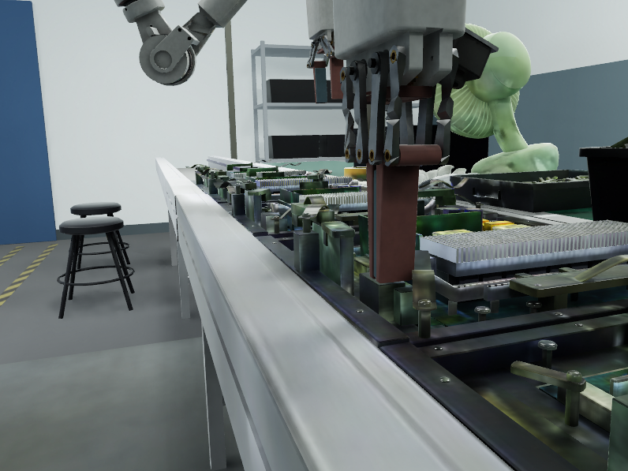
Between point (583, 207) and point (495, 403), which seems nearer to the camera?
point (495, 403)

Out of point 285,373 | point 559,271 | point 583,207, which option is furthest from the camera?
point 583,207

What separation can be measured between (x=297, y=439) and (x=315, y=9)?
30.89 inches

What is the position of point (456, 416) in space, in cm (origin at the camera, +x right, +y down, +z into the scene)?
(5.0, 6.4, 18.1)

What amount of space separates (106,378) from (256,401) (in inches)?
77.00

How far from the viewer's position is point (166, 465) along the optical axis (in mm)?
1431

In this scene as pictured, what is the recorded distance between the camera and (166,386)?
188.4cm

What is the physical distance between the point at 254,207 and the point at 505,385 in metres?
0.47

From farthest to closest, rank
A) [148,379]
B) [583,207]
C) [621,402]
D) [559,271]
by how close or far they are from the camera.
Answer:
[148,379]
[583,207]
[559,271]
[621,402]

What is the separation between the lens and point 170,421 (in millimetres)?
1651

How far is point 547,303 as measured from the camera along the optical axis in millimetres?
303

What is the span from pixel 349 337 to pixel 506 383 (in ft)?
0.25

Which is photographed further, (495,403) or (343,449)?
(495,403)

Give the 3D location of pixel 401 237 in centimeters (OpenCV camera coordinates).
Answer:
(4.7, 0.1, 27.2)

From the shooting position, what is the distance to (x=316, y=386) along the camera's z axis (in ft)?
0.66

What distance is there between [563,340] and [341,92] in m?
0.64

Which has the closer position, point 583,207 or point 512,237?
point 512,237

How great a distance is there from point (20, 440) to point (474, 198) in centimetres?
155.2

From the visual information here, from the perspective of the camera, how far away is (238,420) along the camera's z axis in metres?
0.30

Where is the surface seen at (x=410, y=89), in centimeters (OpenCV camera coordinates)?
(4.7, -7.0, 24.4)

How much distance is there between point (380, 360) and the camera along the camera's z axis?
0.23 meters

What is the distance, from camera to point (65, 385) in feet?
6.30

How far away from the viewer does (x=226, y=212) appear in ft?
2.30
